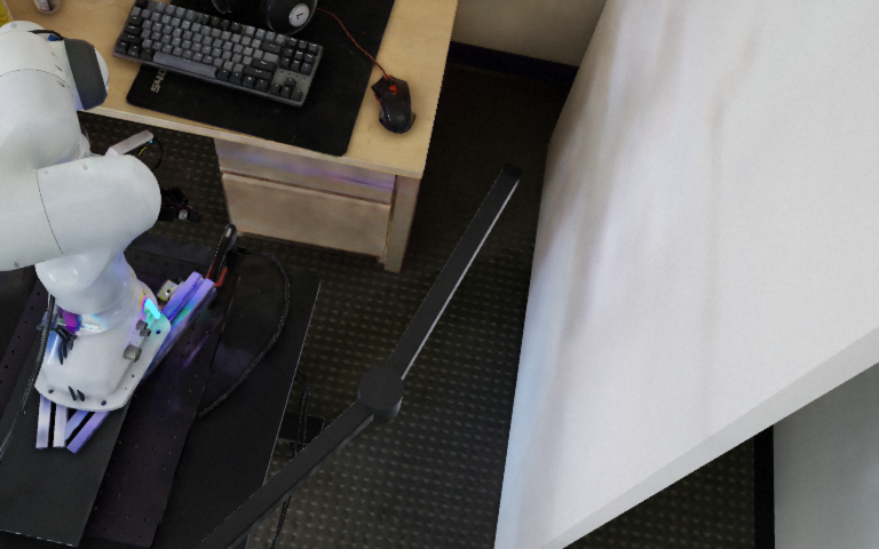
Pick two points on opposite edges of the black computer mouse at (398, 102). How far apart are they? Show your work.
Actual size ~ 6.0 cm
Edges: (378, 108), (410, 100)
Apparent size = sqrt((410 - 378)**2 + (108 - 100)**2) = 33 px
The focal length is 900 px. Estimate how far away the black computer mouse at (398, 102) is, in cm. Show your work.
Distance = focal length * actual size / apparent size = 900 * 6.0 / 33 = 163.6 cm
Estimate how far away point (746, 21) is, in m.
1.022
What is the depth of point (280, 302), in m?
1.513
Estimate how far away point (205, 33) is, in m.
1.646
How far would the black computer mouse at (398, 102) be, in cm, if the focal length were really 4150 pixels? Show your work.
Distance = focal length * actual size / apparent size = 4150 * 6.0 / 33 = 754.5 cm
